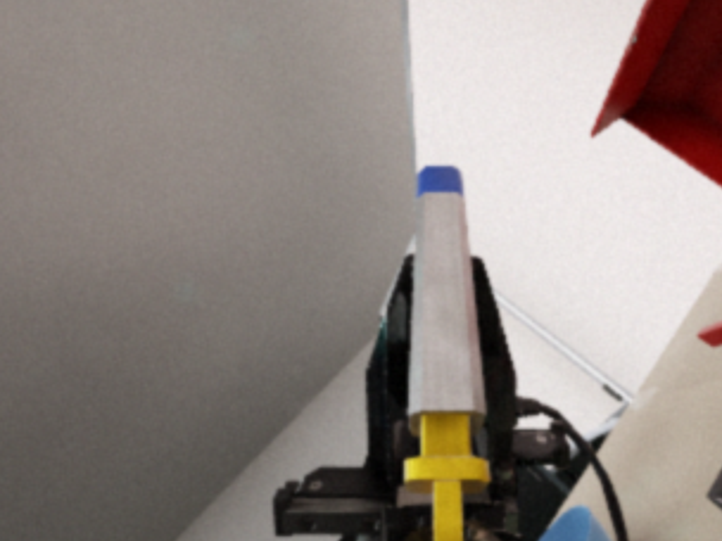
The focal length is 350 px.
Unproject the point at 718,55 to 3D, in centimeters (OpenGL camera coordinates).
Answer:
(20.6, 12.0, -14.9)

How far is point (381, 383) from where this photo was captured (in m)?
0.120

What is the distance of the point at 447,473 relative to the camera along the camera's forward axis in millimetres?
65

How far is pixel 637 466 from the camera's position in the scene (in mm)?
388

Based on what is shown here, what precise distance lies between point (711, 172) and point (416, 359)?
0.738ft

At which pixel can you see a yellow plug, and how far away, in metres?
(447, 444), 0.071 metres

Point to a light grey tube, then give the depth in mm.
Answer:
(435, 293), 91 mm

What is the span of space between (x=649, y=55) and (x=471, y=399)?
0.711 feet

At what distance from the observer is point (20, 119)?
1591mm

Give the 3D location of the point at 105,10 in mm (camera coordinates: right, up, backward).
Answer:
(-812, 937, -1502)

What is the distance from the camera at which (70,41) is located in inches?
59.54

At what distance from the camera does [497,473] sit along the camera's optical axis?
110 millimetres

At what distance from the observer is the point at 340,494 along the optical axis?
122mm

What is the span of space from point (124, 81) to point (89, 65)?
114 mm

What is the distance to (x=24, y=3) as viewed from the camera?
1.399 meters
